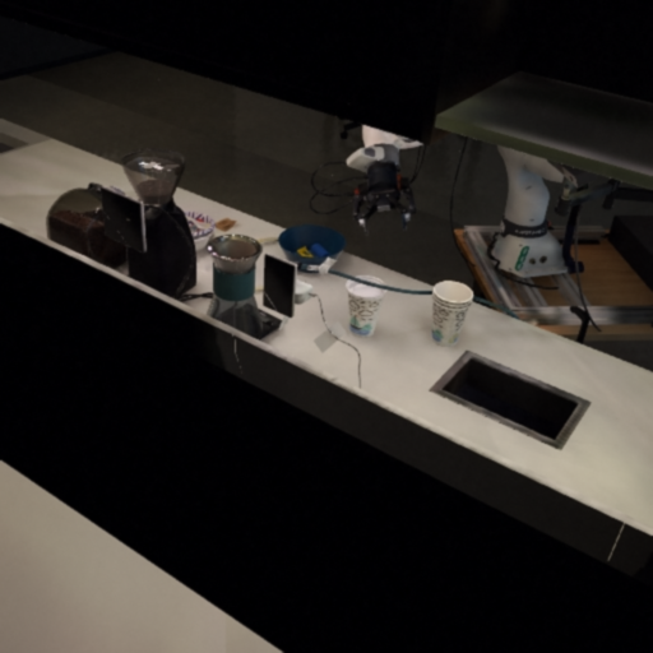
Does the thin rectangular panel located at (120, 231) lie beyond 8 feet of the camera? no
How far back from the lens is the metal filter located at (240, 248)? 5.4 feet
Depth estimate for pixel (223, 482), please. 6.1 feet
Let me know how far beyond pixel (601, 18) the glass coffee maker located at (237, 309) sits along the viewing direction. 1.3 feet
